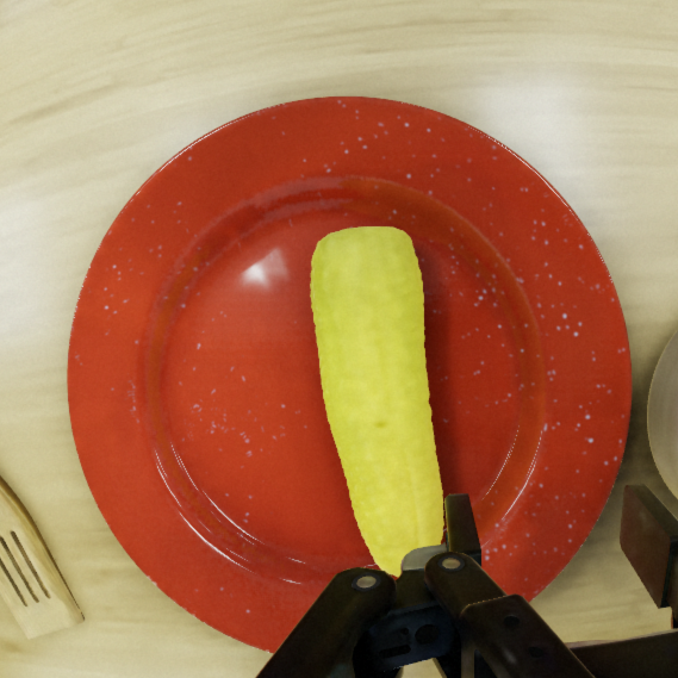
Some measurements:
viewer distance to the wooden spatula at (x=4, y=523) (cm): 28.8
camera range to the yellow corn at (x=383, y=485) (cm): 21.7
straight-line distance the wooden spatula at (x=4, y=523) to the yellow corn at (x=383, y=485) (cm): 23.4
